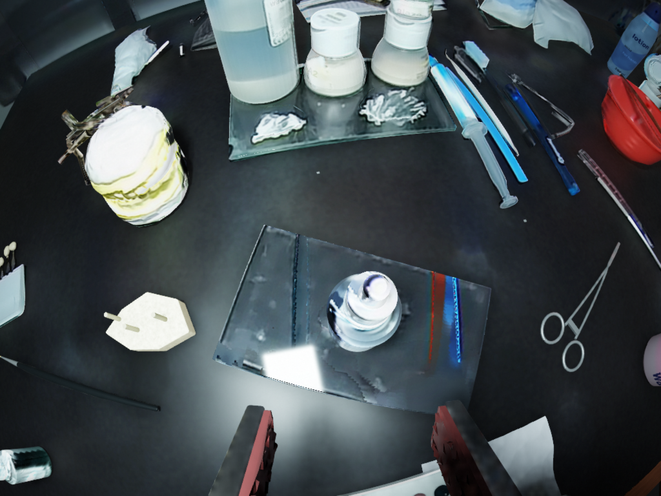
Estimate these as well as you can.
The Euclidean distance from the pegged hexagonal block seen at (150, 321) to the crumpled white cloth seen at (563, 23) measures 557 millimetres.
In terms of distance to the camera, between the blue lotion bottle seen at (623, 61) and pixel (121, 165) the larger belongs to the blue lotion bottle seen at (623, 61).
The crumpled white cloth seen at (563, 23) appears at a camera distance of 272 millimetres.
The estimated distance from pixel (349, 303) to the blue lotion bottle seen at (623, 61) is 552 millimetres.
